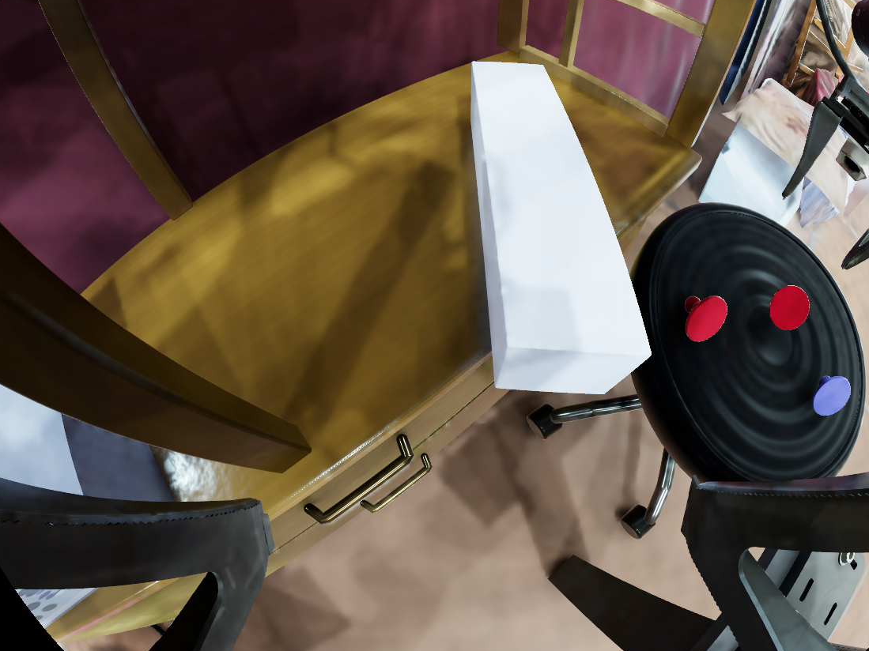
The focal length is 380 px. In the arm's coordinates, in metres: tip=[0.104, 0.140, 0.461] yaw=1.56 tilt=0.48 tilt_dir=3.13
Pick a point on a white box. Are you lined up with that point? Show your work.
White box: pixel (529, 181)
Where the gripper would land: (467, 493)
Error right in the image ≈ 0.028 m
Error up in the image ≈ 0.147 m
Image right, in the arm's axes = (cos(yaw), sin(yaw)) = (cos(1.56), sin(1.56)) = (0.011, 1.000)
Image up, in the arm's axes = (-sin(yaw), cos(yaw)) = (-1.000, 0.011)
Move = error right · image right + error up · image up = 0.028 · (0.011, 1.000) + 0.147 · (-1.000, 0.011) = (-0.147, 0.030) m
New position = tip + move = (0.104, 0.140) + (-0.147, 0.030) = (-0.043, 0.170) m
Distance to move = √((-0.147)² + 0.030²) = 0.150 m
Lined up (within 0.02 m)? 0.150 ≥ 0.02, so no
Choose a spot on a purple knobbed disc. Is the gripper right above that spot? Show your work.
Purple knobbed disc: pixel (823, 399)
Where the gripper would land: (467, 493)
Error right in the image ≈ 0.313 m
Error up in the image ≈ 0.033 m
Image right, in the arm's axes = (cos(yaw), sin(yaw)) = (cos(1.56), sin(1.56)) = (0.011, 1.000)
Image up, in the arm's axes = (-sin(yaw), cos(yaw)) = (-1.000, 0.011)
Move = error right · image right + error up · image up = 0.313 · (0.011, 1.000) + 0.033 · (-1.000, 0.011) = (-0.030, 0.313) m
New position = tip + move = (0.104, 0.140) + (-0.030, 0.313) = (0.074, 0.453) m
Distance to move = √((-0.030)² + 0.313²) = 0.314 m
Lined up (within 0.02 m)? 0.314 ≥ 0.02, so no
